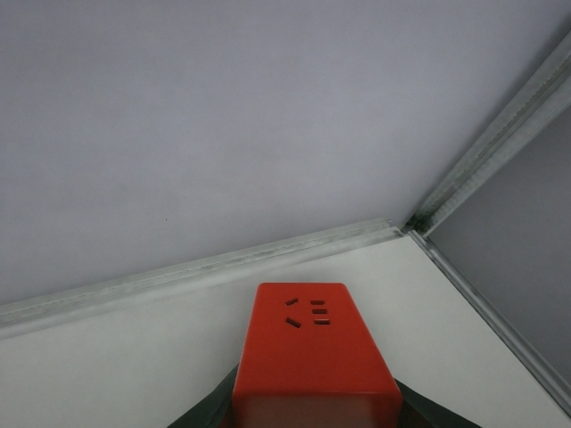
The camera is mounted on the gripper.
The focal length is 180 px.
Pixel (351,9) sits 3.6 inches from the camera.
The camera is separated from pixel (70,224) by 5.4 inches.
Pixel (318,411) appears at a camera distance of 2.4 inches.
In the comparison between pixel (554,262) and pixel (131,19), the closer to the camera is pixel (131,19).
